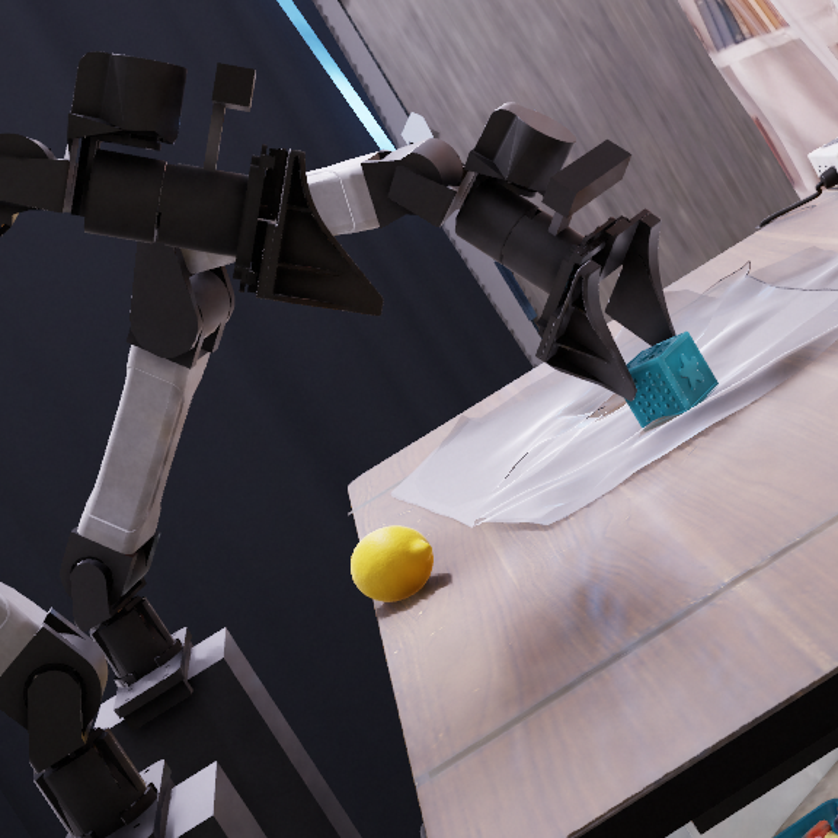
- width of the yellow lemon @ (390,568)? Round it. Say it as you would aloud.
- seven centimetres
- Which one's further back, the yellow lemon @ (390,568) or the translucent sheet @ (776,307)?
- the translucent sheet
